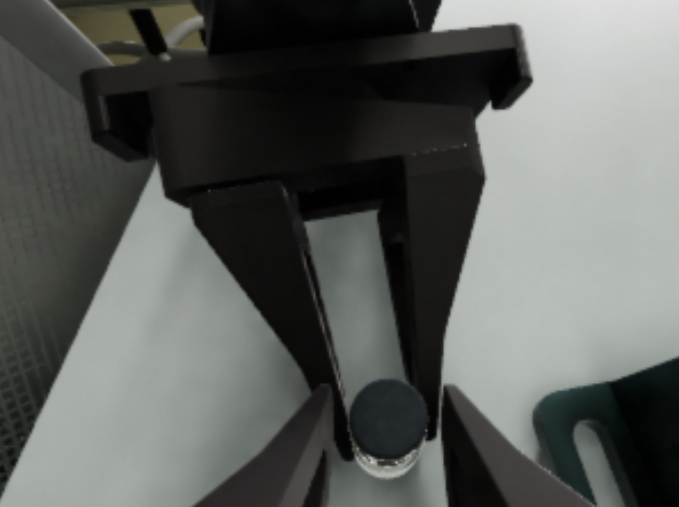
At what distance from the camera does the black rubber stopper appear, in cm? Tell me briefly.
Roughly 10.0 centimeters from the viewpoint.
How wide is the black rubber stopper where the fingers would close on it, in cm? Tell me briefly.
Roughly 1.8 centimeters.
